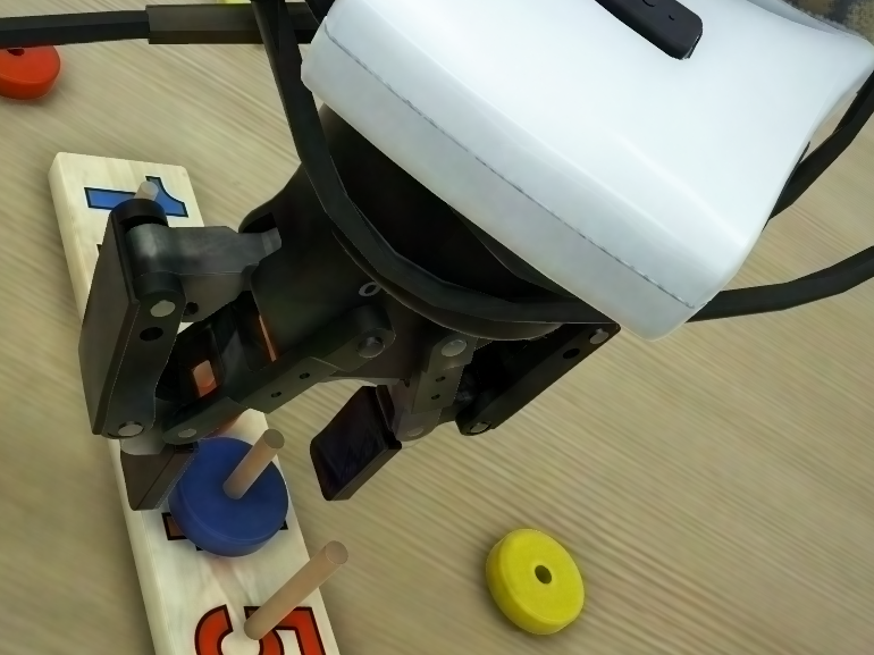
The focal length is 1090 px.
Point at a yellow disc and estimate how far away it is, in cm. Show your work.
Location: (527, 573)
Opposite edges: (502, 539), (567, 625)
Apparent size = sqrt((567 - 502)^2 + (625 - 539)^2) = 108 px
True size: about 3.7 cm
Depth = focal length * true size / apparent size = 1090 * 3.7 / 108 = 37.3 cm
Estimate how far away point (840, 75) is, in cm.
16.2
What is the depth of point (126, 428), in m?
0.258
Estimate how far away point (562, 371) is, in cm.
30.7
